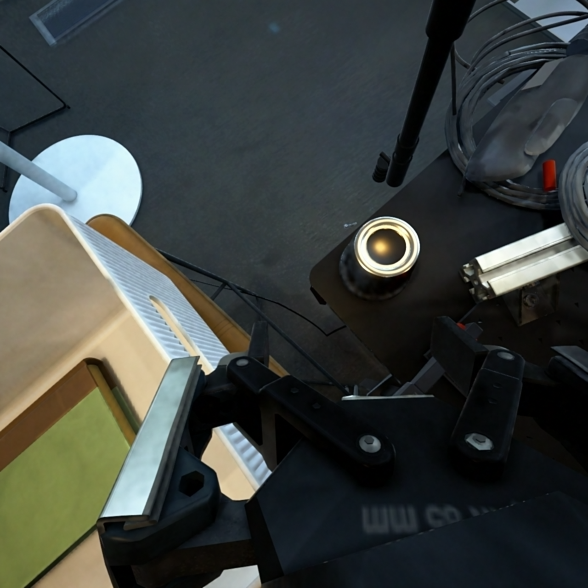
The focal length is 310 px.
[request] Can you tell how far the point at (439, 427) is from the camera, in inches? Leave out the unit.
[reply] 3.4
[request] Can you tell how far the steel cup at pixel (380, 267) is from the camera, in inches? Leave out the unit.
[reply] 10.5
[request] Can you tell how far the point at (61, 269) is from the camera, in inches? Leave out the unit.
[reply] 11.2
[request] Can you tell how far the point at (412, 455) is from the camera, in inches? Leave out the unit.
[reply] 3.0
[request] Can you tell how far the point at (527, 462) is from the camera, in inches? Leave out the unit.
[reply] 2.9
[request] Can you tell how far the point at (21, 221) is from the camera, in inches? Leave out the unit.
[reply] 9.1
